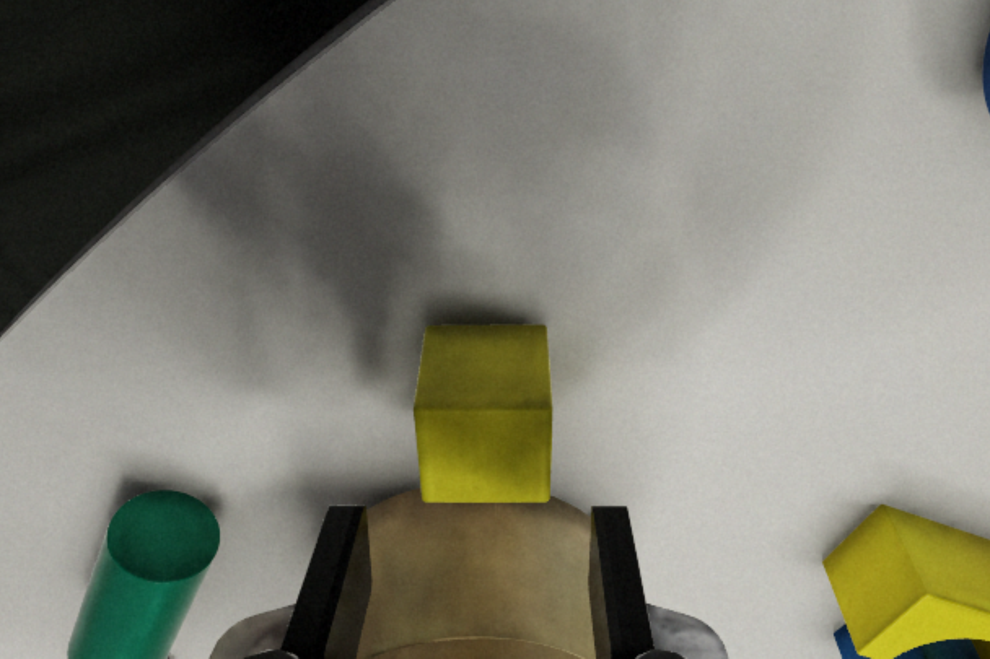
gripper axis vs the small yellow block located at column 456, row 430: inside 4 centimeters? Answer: Yes
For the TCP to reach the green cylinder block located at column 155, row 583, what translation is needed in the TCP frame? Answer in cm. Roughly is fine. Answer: 9 left, 4 down and 3 forward
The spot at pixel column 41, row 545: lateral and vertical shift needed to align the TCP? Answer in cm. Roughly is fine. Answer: 14 left and 5 down
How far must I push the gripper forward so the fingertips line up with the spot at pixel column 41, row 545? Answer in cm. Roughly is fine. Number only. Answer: 6
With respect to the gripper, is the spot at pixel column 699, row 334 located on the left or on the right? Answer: right
